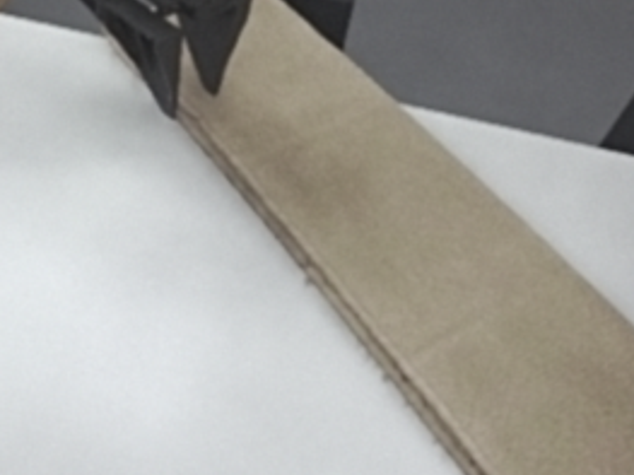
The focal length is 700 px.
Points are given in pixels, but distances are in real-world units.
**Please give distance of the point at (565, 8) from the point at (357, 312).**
1.976 meters

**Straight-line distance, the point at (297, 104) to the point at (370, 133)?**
0.062 meters

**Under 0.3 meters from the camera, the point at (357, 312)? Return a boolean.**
false

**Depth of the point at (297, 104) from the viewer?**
0.553 meters

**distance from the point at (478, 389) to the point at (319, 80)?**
0.280 meters

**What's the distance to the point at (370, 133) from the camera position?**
0.545 meters

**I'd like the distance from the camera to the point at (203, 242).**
0.470 meters

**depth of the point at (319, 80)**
0.574 meters

